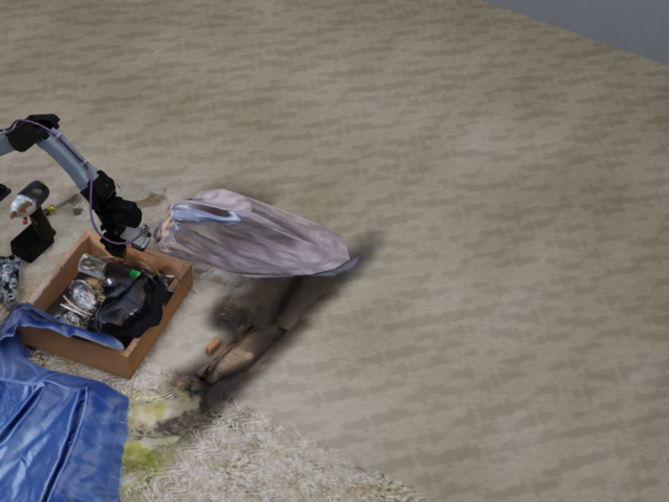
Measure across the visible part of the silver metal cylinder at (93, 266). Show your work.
Real span ~ 9.4 cm
Edges: (79, 261), (109, 272)
Span in pixels = sqrt((109 - 79)**2 + (272 - 261)**2) = 32 px
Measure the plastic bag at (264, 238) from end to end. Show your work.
Real span ~ 57.5 cm
Edges: (165, 213), (347, 260)
Span in pixels = sqrt((347 - 165)**2 + (260 - 213)**2) = 188 px
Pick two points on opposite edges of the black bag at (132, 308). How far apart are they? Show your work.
Real span ~ 16.5 cm
Edges: (105, 296), (160, 321)
Span in pixels = sqrt((160 - 105)**2 + (321 - 296)**2) = 60 px
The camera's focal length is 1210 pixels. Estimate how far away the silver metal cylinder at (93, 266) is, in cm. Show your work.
Depth = focal length * real span / span in pixels = 1210 * 9.4 / 32 = 355.4 cm
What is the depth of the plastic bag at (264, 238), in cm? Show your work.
Depth = focal length * real span / span in pixels = 1210 * 57.5 / 188 = 370.1 cm
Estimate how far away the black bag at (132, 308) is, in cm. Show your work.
Depth = focal length * real span / span in pixels = 1210 * 16.5 / 60 = 332.8 cm
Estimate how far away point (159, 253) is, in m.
3.56
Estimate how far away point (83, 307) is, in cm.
343.4
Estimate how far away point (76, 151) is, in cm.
329.5
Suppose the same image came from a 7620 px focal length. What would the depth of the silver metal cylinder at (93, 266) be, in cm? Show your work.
Depth = focal length * real span / span in pixels = 7620 * 9.4 / 32 = 2238.4 cm
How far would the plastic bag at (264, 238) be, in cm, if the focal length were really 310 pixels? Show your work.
Depth = focal length * real span / span in pixels = 310 * 57.5 / 188 = 94.8 cm
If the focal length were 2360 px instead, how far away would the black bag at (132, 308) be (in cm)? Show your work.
Depth = focal length * real span / span in pixels = 2360 * 16.5 / 60 = 649.0 cm
